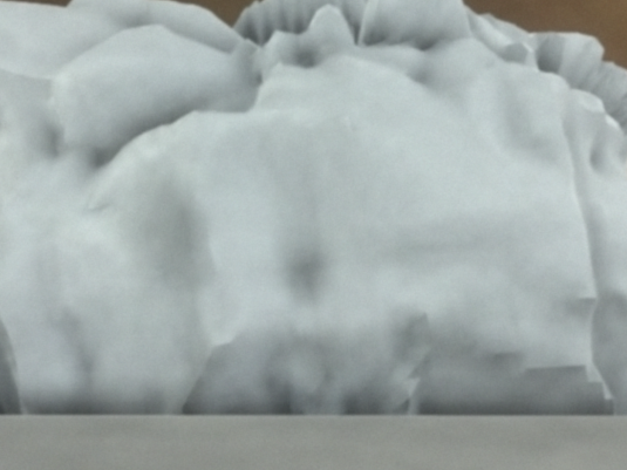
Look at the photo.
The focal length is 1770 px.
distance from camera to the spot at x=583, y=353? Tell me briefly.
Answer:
The camera is 12.7 cm from the spot at x=583, y=353.
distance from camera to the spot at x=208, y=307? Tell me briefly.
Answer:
It's about 12.1 cm away.
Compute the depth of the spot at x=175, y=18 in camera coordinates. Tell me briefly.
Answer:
14.5 cm.
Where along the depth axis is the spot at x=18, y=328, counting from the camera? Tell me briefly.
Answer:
12.7 cm, roughly.
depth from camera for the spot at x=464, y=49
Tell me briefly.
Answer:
It's 13.7 cm away.
